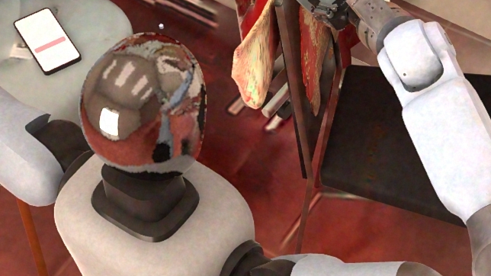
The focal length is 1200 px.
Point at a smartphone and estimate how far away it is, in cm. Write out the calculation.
Pixel: (49, 43)
Endpoints: (29, 52), (64, 30)
Span in the image = sqrt((64 - 29)^2 + (52 - 30)^2) = 41 px
True span: about 8.8 cm
Depth = focal length * true span / span in the image = 1200 * 8.8 / 41 = 257.6 cm
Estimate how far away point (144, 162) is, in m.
1.480
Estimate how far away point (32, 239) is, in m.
2.630
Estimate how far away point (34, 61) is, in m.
2.522
